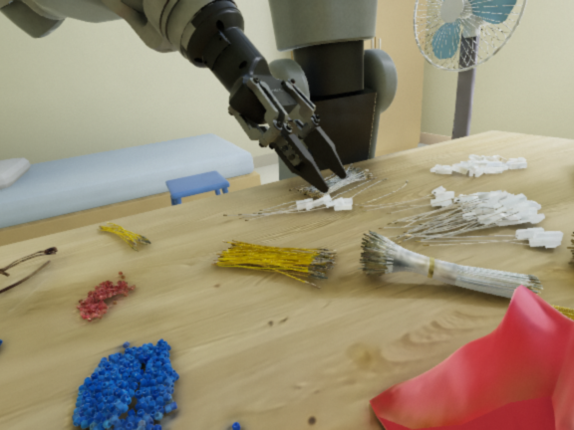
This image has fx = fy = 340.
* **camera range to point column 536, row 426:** 0.15m.
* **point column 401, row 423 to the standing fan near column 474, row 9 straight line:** 1.47m.
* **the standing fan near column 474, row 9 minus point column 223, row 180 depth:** -0.52m.
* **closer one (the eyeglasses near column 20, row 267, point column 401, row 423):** Point column 401, row 423.
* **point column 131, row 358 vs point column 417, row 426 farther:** Point column 131, row 358.
